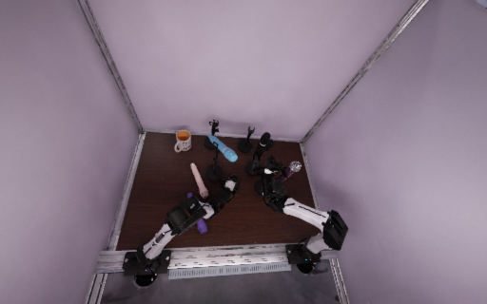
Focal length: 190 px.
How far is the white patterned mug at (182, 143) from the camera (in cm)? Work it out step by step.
Real span ≈ 13.2 cm
Edge pixels: (182, 130), (182, 151)
Span in pixels = 151 - 130 = 21 px
Depth = focal length × real span / span in pixels = 190 × 13.2 / 21 = 119.4 cm
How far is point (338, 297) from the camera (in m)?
0.964
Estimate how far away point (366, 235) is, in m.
0.890
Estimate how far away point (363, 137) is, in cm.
94.0
